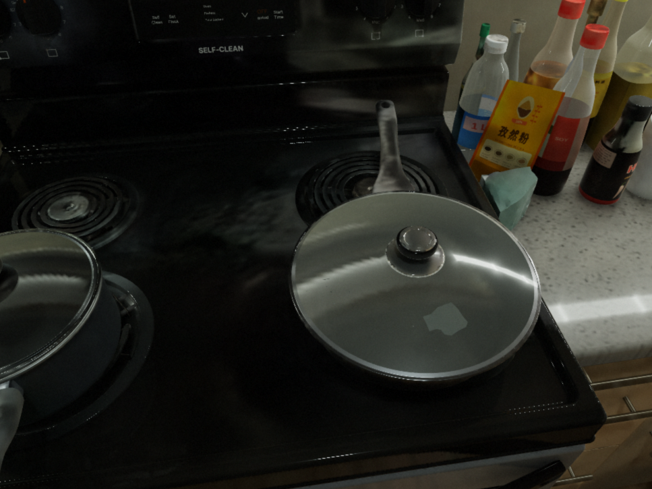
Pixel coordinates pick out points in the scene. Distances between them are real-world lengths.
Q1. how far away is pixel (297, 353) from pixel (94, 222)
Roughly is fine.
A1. 14 inches

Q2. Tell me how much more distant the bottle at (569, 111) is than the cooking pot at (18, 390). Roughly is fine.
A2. 11 inches

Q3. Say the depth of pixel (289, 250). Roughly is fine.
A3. 26 inches

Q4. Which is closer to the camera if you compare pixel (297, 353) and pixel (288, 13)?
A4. pixel (297, 353)

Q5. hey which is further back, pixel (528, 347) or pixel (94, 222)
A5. pixel (94, 222)

